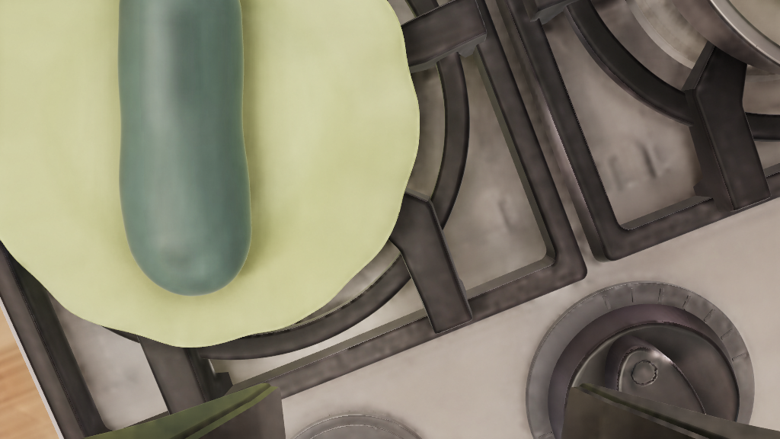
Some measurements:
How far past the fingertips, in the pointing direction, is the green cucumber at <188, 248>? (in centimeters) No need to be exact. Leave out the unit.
5

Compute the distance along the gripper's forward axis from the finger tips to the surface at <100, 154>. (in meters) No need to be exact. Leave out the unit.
0.08

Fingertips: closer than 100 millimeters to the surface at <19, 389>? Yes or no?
No.

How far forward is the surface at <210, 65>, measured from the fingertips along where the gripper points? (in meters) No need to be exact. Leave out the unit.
0.08

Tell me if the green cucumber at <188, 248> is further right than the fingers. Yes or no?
No.

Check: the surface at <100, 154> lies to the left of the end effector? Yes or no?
Yes.

